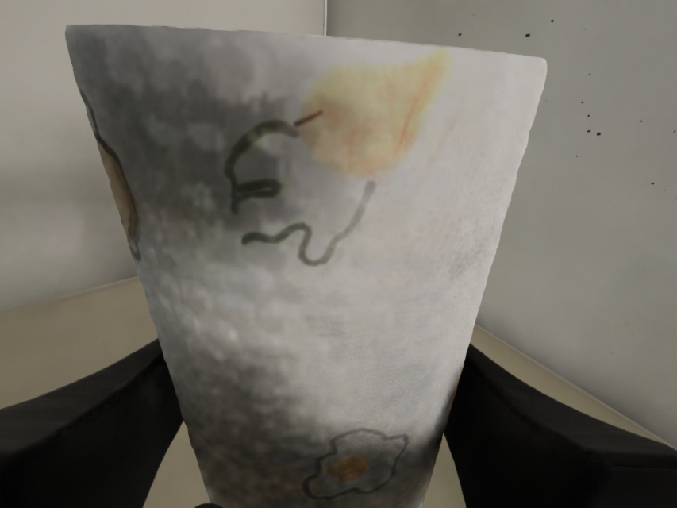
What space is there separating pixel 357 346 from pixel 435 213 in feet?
0.077

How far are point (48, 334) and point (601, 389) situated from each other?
0.779 meters

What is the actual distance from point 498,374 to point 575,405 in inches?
18.07

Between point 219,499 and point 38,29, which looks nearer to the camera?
point 219,499

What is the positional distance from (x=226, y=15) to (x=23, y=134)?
0.349 m

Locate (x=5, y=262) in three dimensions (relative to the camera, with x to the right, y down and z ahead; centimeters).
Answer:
(-50.8, 1.3, 54.3)

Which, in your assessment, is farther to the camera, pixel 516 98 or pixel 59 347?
pixel 59 347

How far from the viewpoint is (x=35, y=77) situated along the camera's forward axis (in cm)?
47.6

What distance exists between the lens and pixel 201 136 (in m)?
0.038

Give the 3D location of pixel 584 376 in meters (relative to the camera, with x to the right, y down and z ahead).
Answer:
(0.331, 0.164, 0.437)

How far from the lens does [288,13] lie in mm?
619

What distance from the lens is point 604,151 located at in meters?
0.358

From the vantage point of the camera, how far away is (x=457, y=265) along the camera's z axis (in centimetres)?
5.2

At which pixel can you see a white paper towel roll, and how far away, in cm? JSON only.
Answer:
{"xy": [321, 245], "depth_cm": 4.3}

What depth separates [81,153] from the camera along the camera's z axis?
1.766ft

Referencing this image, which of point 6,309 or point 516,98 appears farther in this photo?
point 6,309

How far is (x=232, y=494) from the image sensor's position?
81 millimetres

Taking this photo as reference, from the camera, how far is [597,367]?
42.1cm
